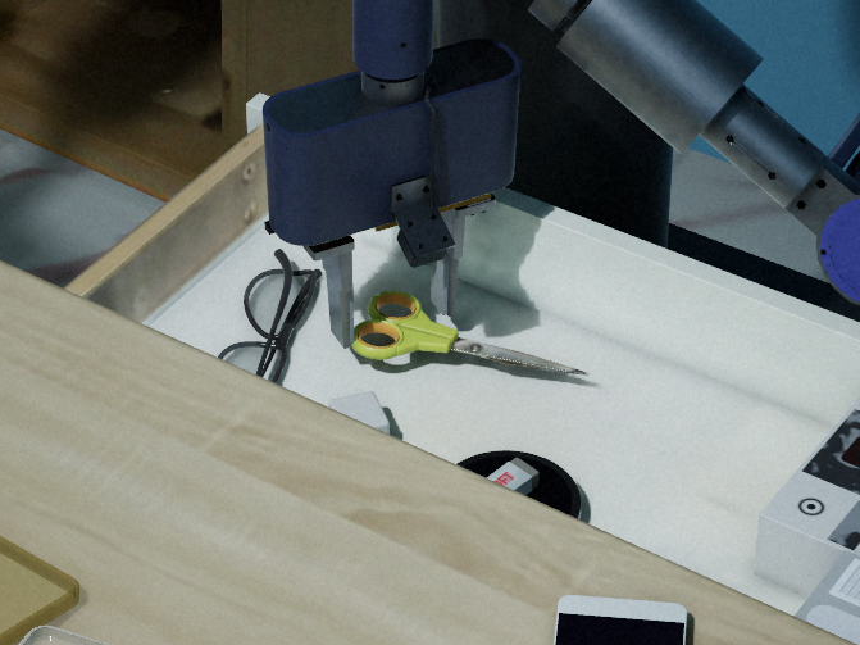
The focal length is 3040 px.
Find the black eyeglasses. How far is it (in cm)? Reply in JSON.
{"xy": [277, 300], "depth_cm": 195.8}
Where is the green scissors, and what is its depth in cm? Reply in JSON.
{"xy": [415, 335], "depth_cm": 189.6}
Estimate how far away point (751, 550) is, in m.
1.78
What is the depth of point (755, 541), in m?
1.79
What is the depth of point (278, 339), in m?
1.92
